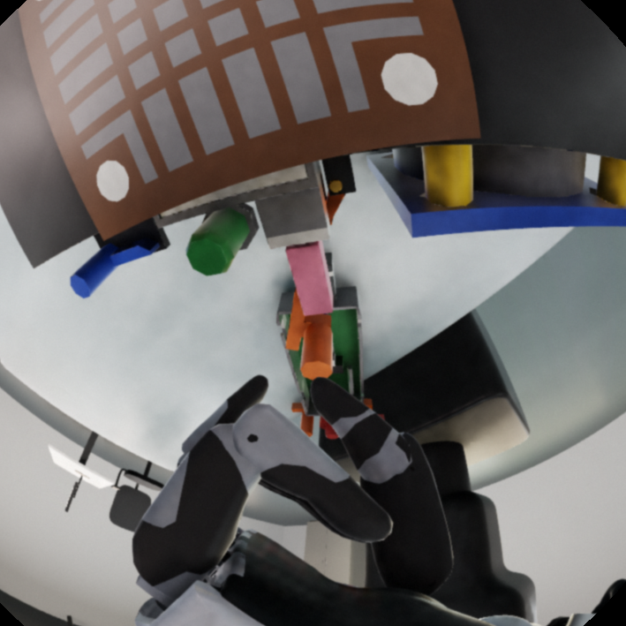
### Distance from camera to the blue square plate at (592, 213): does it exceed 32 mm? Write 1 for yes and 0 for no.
1

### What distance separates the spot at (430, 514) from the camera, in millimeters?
82

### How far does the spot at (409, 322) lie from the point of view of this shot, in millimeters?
266

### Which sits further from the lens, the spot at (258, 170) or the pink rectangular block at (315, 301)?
pink rectangular block at (315, 301)

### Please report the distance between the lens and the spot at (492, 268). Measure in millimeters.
221

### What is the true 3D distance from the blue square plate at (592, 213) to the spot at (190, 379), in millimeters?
407

